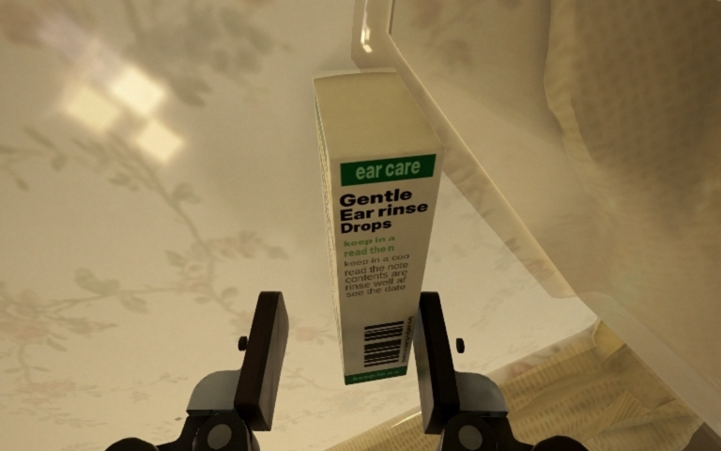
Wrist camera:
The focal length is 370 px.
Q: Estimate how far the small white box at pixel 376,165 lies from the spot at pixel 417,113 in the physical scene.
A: Roughly 20 mm in a straight line.
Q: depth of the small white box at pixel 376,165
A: I'd estimate 73 mm.
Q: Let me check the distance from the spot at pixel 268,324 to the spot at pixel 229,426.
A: Best guess: 28 mm.
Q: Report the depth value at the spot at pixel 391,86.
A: That's 94 mm.
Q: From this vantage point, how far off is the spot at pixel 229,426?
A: Somewhere near 88 mm.
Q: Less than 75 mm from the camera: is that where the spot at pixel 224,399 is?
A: Nope
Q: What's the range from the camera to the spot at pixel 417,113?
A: I'd estimate 84 mm.
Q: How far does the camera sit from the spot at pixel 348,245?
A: Its depth is about 86 mm.
